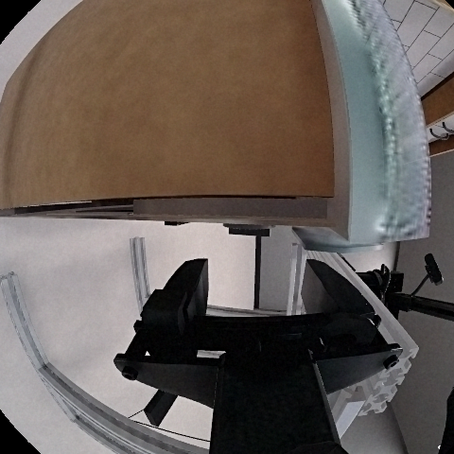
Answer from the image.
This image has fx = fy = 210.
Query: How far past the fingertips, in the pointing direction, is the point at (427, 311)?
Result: 5 centimetres.
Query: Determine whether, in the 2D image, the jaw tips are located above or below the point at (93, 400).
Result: Above.
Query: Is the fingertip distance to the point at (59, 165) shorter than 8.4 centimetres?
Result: No.
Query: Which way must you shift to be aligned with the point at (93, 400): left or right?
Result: Left.
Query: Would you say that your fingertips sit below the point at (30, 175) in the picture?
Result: Yes.
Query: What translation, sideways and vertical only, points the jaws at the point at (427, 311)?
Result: Right: 25 centimetres, down: 11 centimetres.
